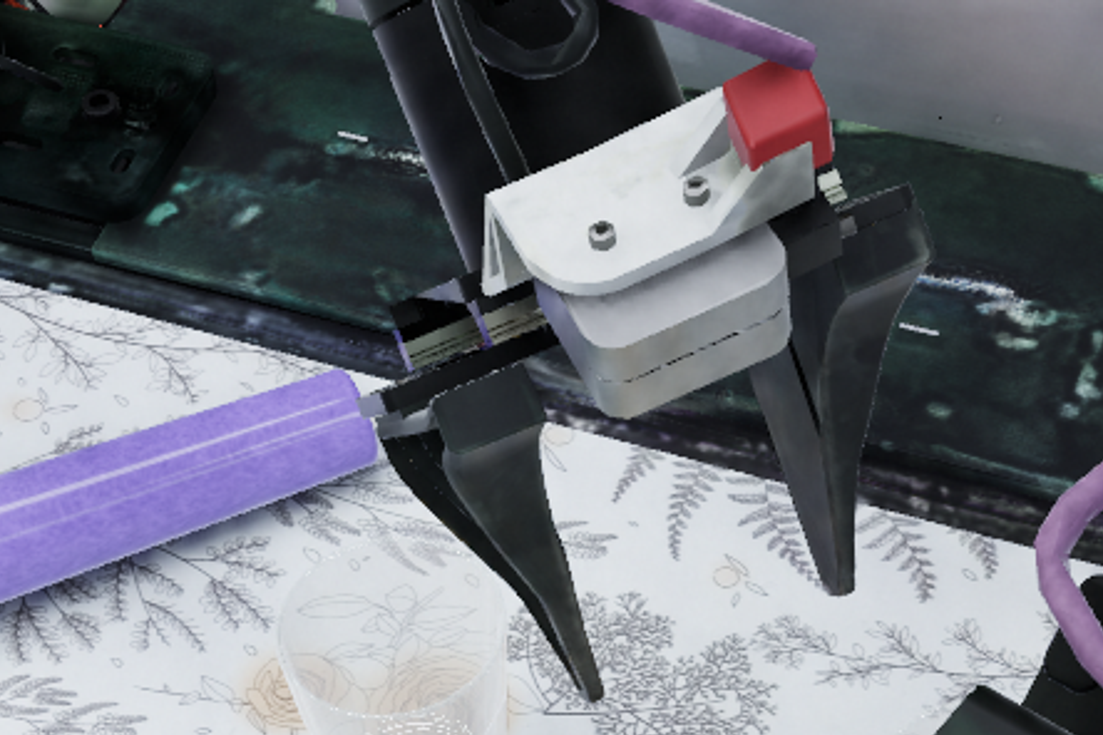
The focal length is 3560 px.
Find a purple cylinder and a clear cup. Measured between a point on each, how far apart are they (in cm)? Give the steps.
Purple cylinder: at (135, 487), depth ≈ 100.5 cm
Clear cup: at (386, 636), depth ≈ 95.8 cm
Offset across the image ≈ 8.5 cm
Depth offset = 100.5 - 95.8 = 4.7 cm
Straight-line distance = √(offset across the image² + depth offset²) = √(8.5² + 4.7²) = 9.7 cm
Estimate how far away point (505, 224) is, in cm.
67.8
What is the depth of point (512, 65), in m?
0.72
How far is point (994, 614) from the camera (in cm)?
99.3
